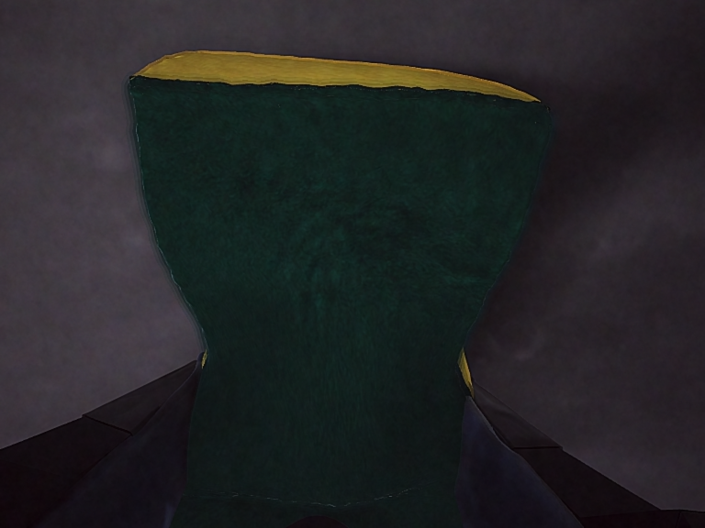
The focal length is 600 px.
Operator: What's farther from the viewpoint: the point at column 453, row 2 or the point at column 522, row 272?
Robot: the point at column 522, row 272
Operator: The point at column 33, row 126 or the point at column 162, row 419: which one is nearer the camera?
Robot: the point at column 162, row 419
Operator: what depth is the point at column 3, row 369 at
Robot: 16.7cm
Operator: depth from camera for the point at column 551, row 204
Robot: 14.7cm
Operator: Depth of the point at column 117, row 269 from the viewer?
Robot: 15.6cm
